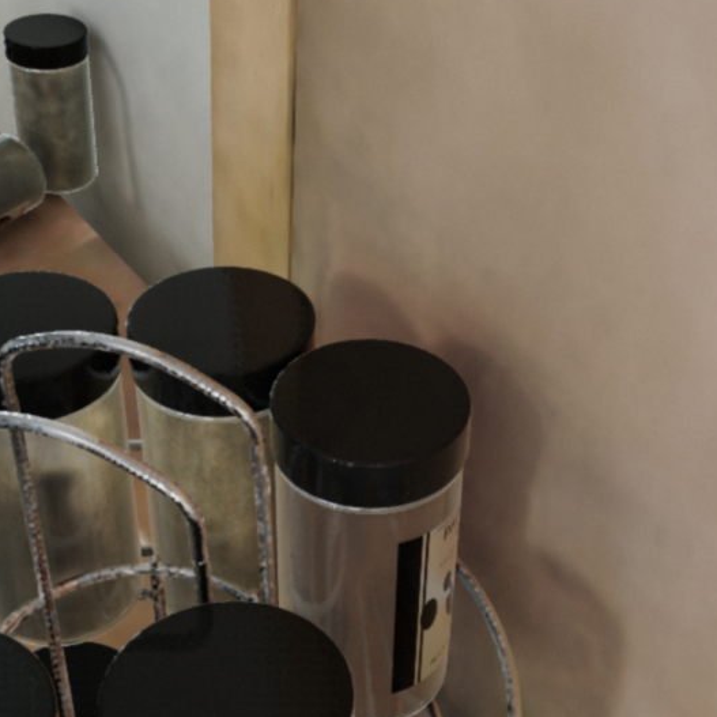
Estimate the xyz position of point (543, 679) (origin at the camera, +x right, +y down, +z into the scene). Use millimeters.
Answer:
(48, 84, 371)

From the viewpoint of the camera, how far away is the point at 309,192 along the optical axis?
40.0cm

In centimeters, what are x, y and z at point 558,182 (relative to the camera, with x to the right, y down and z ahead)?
(4.3, -3.7, 30.6)

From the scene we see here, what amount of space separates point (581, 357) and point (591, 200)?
0.04 m

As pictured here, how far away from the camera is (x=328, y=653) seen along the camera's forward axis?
25.7 centimetres

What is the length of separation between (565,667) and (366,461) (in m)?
0.10

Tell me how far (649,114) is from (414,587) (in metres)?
0.12

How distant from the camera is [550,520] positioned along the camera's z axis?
34.6 cm

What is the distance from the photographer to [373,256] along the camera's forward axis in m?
0.38

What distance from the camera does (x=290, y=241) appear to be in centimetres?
41.7

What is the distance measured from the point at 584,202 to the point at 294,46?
0.378 ft

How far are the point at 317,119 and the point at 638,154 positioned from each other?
0.407 feet

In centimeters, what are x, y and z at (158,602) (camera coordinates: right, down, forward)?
(-5.0, 6.1, 36.0)

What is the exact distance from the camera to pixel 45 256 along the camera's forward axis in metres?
0.77

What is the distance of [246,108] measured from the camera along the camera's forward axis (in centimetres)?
41.5

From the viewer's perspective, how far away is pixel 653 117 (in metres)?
0.28

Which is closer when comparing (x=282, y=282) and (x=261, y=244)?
(x=282, y=282)

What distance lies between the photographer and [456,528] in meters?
0.33

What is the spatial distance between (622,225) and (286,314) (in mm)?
87
